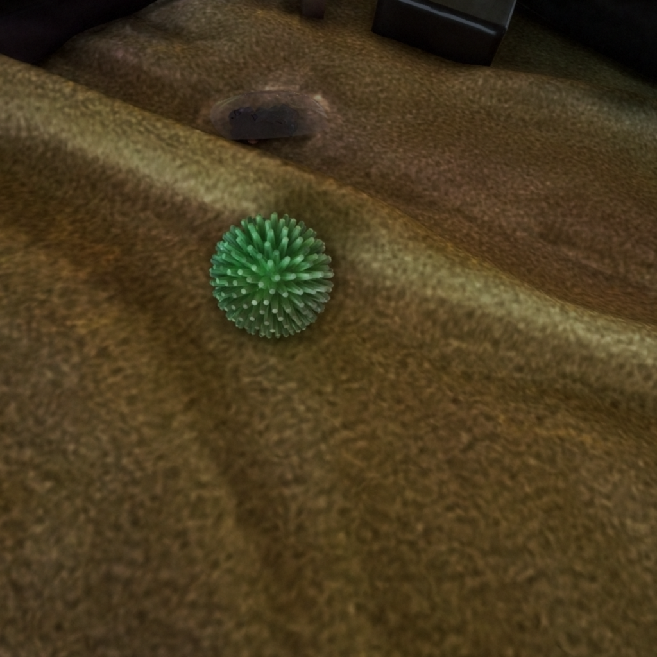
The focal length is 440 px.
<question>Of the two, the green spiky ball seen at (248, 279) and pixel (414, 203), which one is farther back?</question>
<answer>pixel (414, 203)</answer>
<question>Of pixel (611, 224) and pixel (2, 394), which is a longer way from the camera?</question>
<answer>pixel (611, 224)</answer>
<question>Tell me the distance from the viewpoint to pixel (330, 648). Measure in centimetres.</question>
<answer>10.2</answer>
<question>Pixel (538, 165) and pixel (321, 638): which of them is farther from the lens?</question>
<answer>pixel (538, 165)</answer>
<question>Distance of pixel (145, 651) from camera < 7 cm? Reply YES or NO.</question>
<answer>NO</answer>
